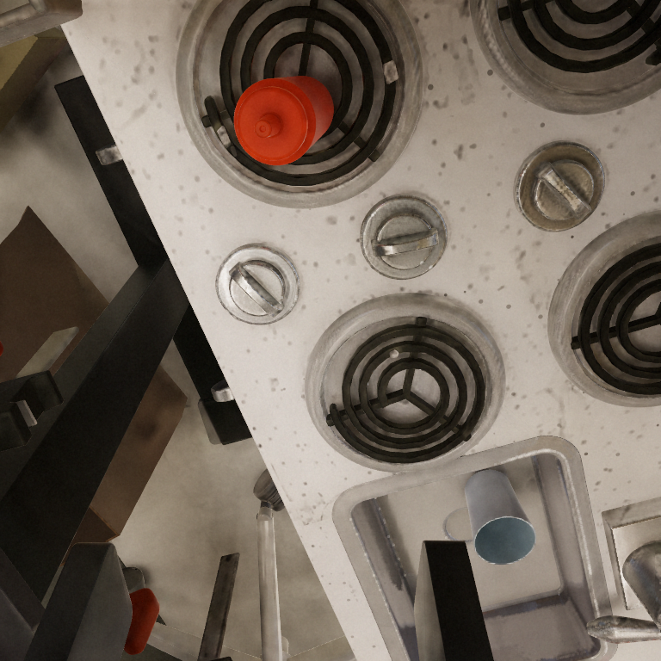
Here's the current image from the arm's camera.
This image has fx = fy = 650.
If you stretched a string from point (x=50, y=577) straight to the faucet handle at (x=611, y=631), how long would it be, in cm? around 43 cm
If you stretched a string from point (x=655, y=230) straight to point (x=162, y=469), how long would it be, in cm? around 96 cm
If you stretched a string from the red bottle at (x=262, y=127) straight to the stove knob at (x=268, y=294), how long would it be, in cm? around 16 cm
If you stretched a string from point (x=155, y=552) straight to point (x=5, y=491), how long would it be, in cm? around 83 cm
